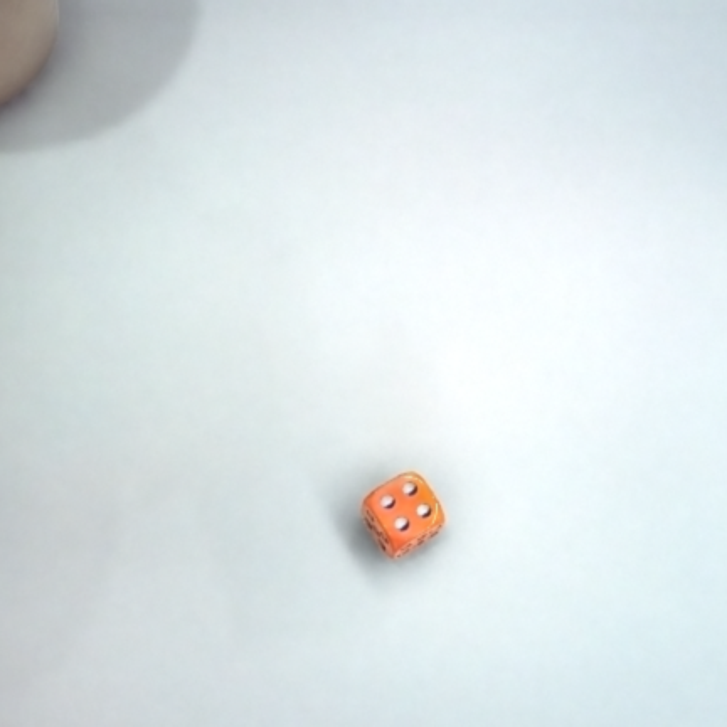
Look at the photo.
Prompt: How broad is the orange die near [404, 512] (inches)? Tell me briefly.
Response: Looks like 0.6 in.

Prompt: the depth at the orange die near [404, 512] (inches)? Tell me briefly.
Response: It's roughly 8.2 in from the lens.

